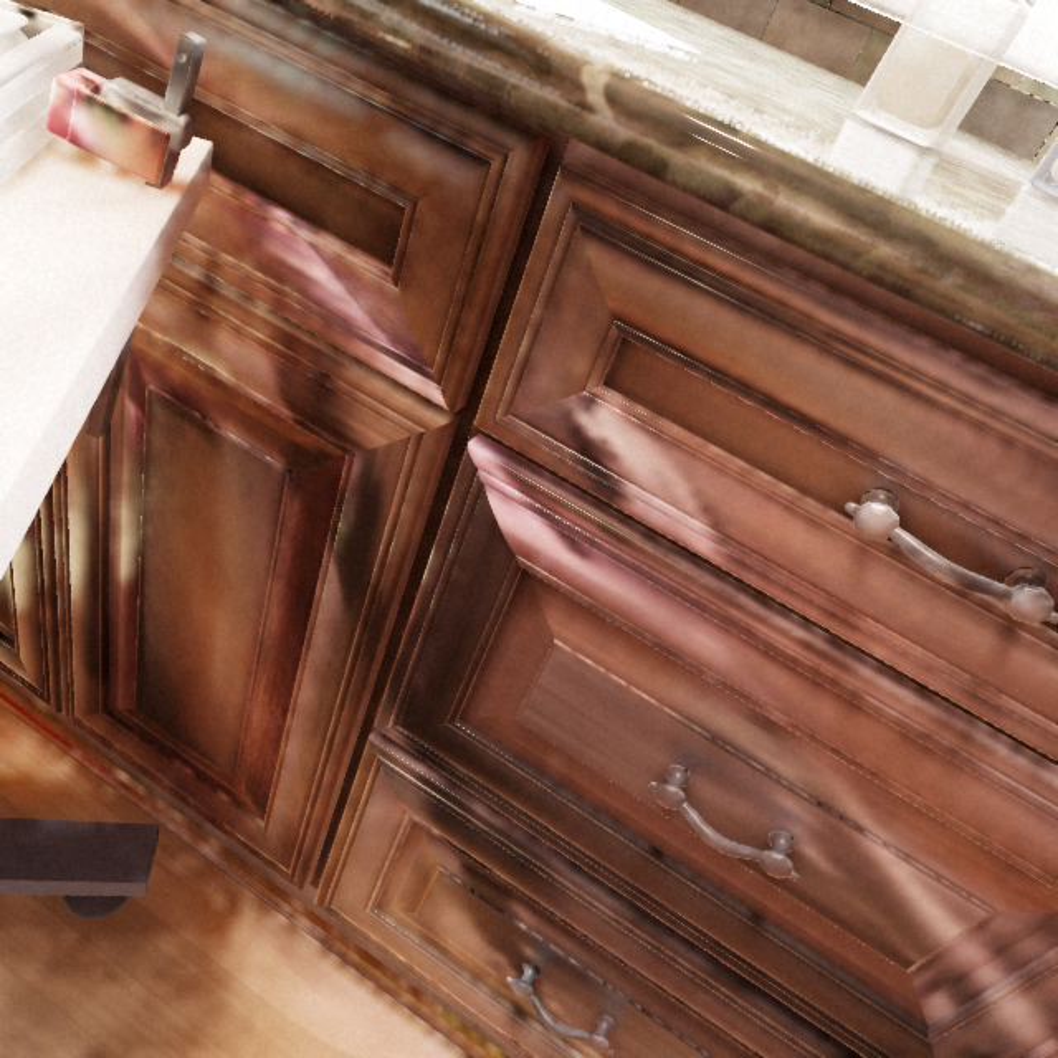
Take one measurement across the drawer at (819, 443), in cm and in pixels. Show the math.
Actual span ~ 15.1 cm
Opposite edges: (742, 578), (891, 319)
Span in pixels = sqrt((891 - 742)**2 + (578 - 319)**2) = 299 px
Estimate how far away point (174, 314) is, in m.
0.539
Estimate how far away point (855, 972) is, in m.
0.549
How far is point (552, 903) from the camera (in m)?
0.649
